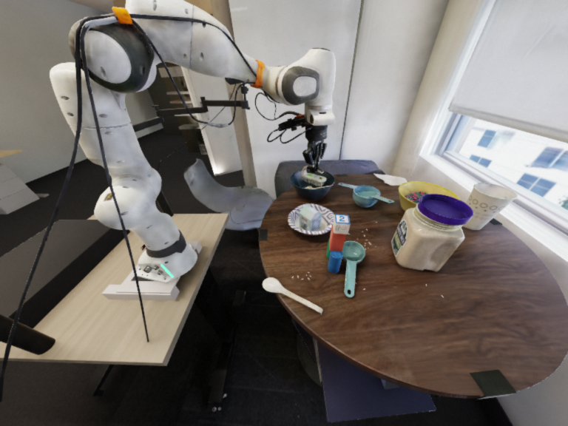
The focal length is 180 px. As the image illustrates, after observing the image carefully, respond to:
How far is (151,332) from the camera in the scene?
59.6 cm

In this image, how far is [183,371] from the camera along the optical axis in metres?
1.162

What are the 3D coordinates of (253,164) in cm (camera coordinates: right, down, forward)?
(-35.6, -56.2, 211.7)

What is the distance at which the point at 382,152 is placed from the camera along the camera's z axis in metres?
1.918

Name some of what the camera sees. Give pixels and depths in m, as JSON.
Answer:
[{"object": "white cup", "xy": [491, 194], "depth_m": 0.547}, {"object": "white scrub brush", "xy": [318, 178], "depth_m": 0.710}, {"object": "purple lid", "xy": [451, 213], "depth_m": 0.392}, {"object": "teal measuring cup", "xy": [350, 255], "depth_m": 0.497}, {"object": "large beige jar", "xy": [419, 253], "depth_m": 0.422}]

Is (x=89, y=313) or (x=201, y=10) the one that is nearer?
(x=201, y=10)

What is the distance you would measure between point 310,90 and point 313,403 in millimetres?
1504

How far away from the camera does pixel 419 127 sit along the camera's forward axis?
5.103 feet

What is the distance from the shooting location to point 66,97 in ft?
1.179

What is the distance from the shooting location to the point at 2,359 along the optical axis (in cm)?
56.8

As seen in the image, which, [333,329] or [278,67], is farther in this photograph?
[278,67]

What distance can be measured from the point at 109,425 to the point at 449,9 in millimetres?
3316

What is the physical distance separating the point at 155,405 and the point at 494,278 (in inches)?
65.89

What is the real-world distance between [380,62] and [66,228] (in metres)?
2.338

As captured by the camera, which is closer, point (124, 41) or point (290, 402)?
point (124, 41)

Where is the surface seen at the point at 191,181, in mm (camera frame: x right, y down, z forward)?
(-886, -300, 1743)

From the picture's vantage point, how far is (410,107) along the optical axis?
1.657 meters

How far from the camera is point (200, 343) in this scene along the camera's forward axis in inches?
50.42
